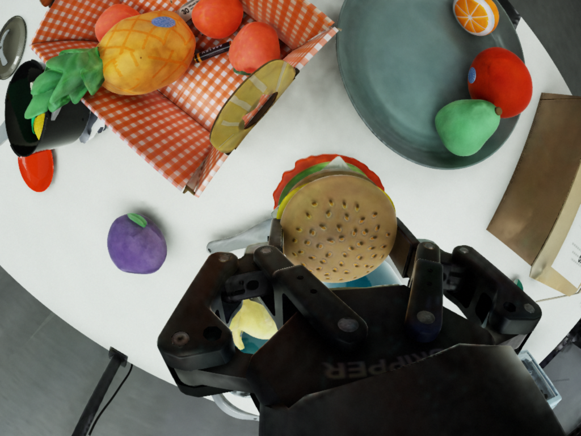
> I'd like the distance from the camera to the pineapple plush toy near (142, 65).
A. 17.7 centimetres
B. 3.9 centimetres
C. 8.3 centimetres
A
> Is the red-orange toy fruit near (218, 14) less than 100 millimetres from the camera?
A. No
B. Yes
A
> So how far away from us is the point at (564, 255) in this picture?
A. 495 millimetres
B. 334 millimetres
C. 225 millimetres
C
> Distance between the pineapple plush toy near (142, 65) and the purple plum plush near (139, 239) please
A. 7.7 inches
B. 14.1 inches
A
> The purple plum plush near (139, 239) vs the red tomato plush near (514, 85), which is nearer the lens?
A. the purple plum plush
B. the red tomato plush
B
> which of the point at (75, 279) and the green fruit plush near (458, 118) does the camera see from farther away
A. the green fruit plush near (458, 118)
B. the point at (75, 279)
B
